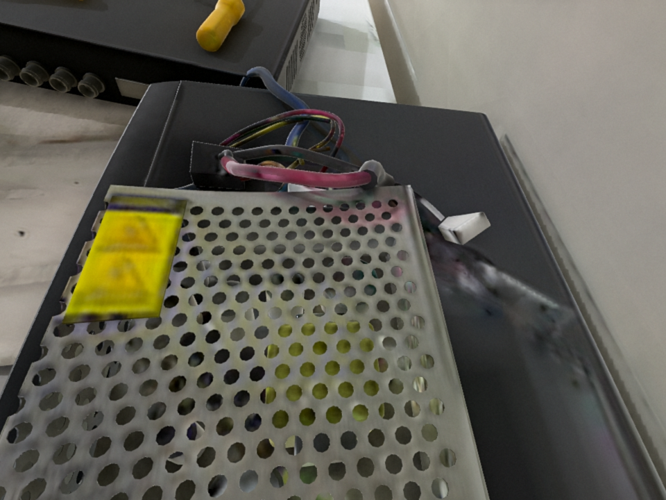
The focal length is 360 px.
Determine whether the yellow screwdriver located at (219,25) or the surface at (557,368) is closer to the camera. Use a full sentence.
Of the yellow screwdriver located at (219,25) and the surface at (557,368), the one in front from the camera's view is the surface at (557,368).

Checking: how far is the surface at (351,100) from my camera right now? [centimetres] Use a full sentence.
As far as I can tell, the surface at (351,100) is 22.8 cm from the camera.

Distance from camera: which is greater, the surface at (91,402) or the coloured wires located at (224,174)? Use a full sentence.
Of the surface at (91,402) and the coloured wires located at (224,174), the one farther from the camera is the coloured wires located at (224,174).

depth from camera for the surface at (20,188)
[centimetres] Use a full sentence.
Looking through the camera, the surface at (20,188) is about 21.2 cm away.

